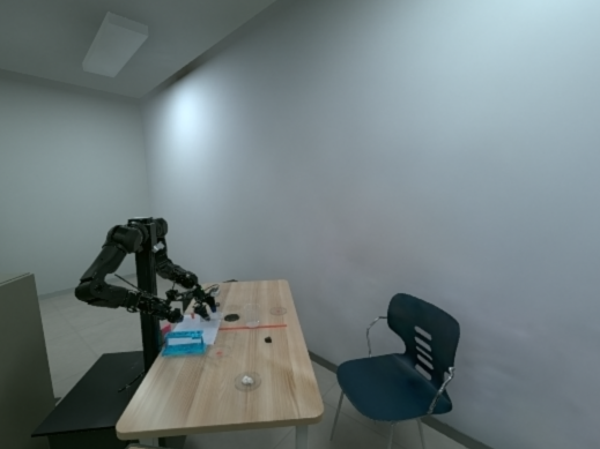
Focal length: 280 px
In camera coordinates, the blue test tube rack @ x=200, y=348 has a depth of 1.10 metres.
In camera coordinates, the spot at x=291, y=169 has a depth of 2.19 metres.
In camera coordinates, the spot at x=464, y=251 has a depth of 1.45 metres.
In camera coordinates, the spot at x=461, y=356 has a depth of 1.51 metres.
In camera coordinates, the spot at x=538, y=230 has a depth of 1.26 metres.
